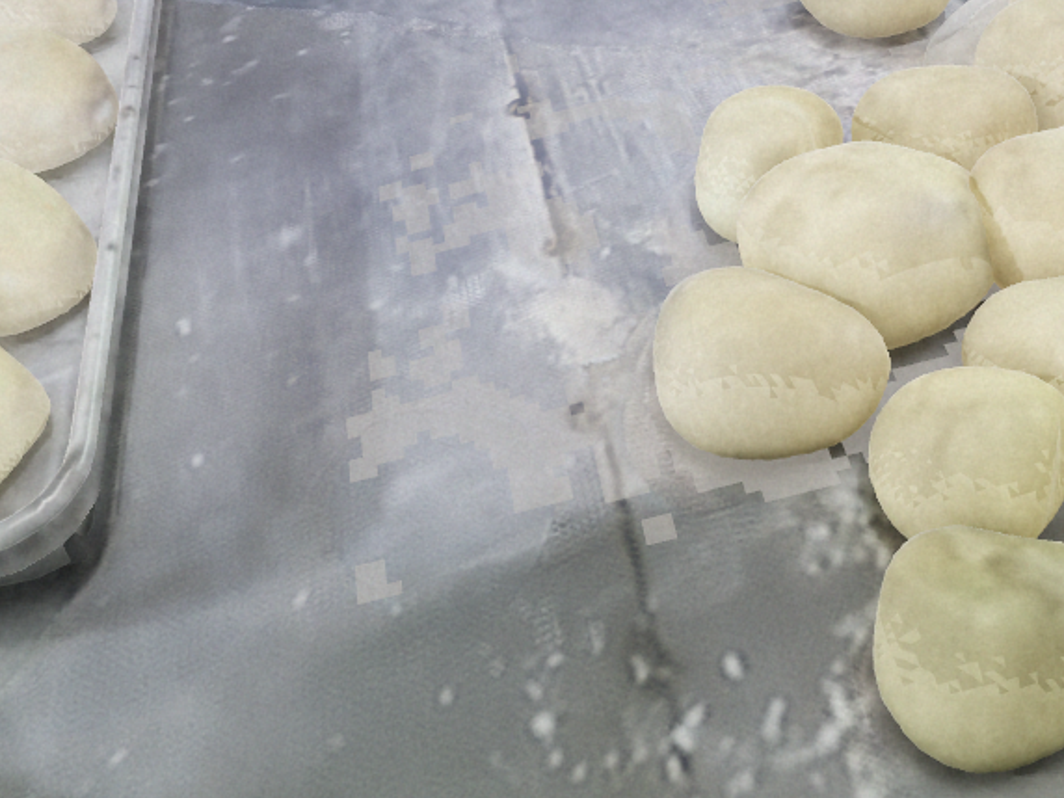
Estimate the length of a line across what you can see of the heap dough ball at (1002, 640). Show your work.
True span ~ 6.1 cm
Opposite edges: (981, 773), (1020, 535)
Apparent span = sqrt((1020 - 981)**2 + (773 - 535)**2) = 241 px
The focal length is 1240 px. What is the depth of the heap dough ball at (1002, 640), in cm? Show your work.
Distance = focal length * true span / apparent span = 1240 * 6.1 / 241 = 31.4 cm
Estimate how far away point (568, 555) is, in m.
0.38
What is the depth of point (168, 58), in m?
0.59
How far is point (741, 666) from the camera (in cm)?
34.7
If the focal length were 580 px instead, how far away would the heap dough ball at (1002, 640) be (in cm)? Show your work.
Distance = focal length * true span / apparent span = 580 * 6.1 / 241 = 14.7 cm
